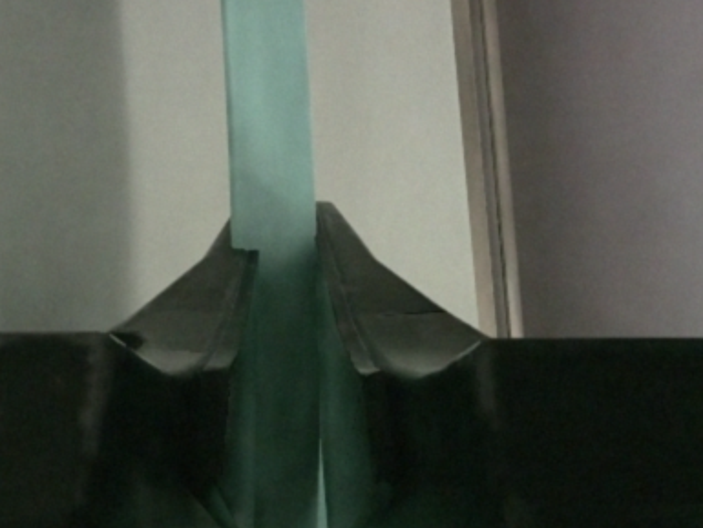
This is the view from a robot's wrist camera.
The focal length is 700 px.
<question>Is the spot at pixel [440, 384] or the spot at pixel [282, 355] the nearer one?</question>
<answer>The spot at pixel [440, 384]</answer>
<question>Next: the spot at pixel [358, 359] or the spot at pixel [269, 348], which is closer to the camera?</question>
<answer>The spot at pixel [358, 359]</answer>
<question>Tell me how much more distant the spot at pixel [331, 285] is than the spot at pixel [397, 505].</question>
<answer>4.0 centimeters</answer>
<question>what depth is the spot at pixel [411, 501] at</question>
<answer>5.3 centimeters</answer>
<question>Give the 3D distance separating the spot at pixel [358, 359] and the spot at pixel [397, 505].</question>
<answer>1.8 centimeters</answer>
